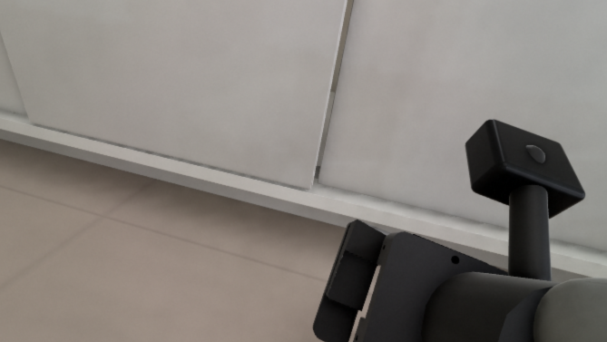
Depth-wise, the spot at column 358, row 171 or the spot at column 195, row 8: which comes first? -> The spot at column 195, row 8
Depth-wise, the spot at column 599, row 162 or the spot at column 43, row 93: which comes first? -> The spot at column 599, row 162
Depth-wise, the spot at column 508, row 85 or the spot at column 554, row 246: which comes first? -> The spot at column 508, row 85
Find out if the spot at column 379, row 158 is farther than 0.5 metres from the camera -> No
